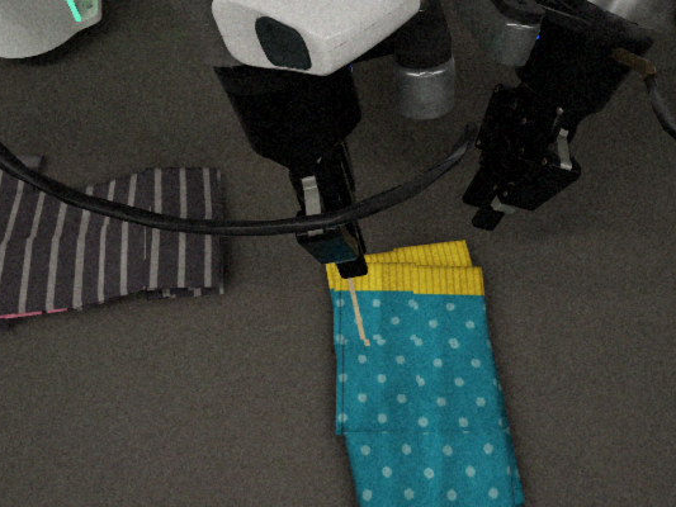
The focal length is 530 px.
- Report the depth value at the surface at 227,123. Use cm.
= 64
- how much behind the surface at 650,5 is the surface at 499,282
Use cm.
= 23
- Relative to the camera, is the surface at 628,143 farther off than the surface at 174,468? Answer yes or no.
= yes
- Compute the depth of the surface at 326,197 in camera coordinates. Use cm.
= 33
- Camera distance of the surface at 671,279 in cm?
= 56
